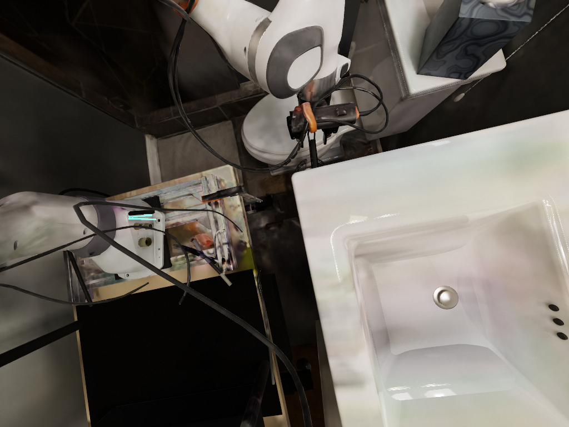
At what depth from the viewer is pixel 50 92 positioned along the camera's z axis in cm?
83.1

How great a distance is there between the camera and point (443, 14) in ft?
1.246

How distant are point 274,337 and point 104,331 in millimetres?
669

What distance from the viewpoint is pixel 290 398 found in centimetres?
121.1

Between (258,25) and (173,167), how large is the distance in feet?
4.434

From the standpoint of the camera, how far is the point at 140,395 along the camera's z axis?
542 mm

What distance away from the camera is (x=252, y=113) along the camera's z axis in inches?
35.39

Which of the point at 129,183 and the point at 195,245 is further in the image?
the point at 129,183

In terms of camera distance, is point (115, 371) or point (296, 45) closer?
point (296, 45)

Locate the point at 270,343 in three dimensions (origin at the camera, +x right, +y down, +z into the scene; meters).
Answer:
(-0.008, 0.077, 0.110)

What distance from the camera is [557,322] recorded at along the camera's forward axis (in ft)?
1.096

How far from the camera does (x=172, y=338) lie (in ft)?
1.775

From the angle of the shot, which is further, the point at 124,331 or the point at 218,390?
the point at 124,331

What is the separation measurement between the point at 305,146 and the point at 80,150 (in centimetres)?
108.7

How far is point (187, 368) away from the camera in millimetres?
531

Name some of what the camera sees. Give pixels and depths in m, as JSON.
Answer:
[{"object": "toilet", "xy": [285, 157], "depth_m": 0.891}]

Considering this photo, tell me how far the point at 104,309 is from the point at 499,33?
1.151 metres

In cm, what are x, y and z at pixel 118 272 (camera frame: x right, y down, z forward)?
(-41.3, 14.7, 46.3)
